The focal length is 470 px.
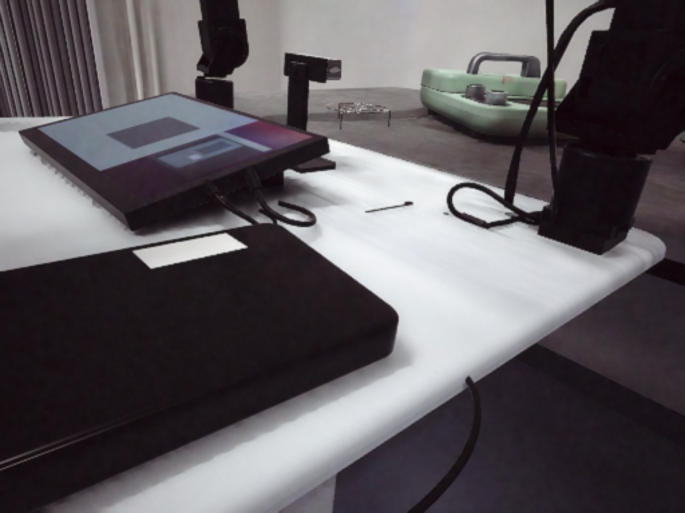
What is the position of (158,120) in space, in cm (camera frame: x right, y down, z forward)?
(-18.2, -13.4, 46.0)

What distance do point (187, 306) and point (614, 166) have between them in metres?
0.30

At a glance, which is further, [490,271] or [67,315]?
[490,271]

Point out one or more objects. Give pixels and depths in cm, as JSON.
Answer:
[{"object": "display", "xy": [145, 166], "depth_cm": 35.9}, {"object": "black flat box", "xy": [105, 368], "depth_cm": 15.1}, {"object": "green breakfast machine", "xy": [507, 107], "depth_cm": 71.6}]

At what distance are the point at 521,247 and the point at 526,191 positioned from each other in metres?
0.18

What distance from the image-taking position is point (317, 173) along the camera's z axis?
50.1 centimetres

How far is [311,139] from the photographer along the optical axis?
15.23 inches

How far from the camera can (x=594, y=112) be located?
14.13 inches

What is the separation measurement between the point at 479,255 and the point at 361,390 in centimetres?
17.6

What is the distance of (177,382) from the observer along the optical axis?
148 millimetres

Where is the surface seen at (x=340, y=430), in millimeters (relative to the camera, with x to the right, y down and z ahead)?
(-1, 62, 164)

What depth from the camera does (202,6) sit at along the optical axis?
2.346ft

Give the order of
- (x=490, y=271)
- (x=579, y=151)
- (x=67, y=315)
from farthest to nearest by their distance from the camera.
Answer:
(x=579, y=151), (x=490, y=271), (x=67, y=315)

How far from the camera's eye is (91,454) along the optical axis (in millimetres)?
128

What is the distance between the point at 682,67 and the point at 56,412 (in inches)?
15.63

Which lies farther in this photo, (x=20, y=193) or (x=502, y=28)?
(x=502, y=28)

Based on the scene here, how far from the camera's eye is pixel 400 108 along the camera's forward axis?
1054 mm

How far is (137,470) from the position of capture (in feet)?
0.46
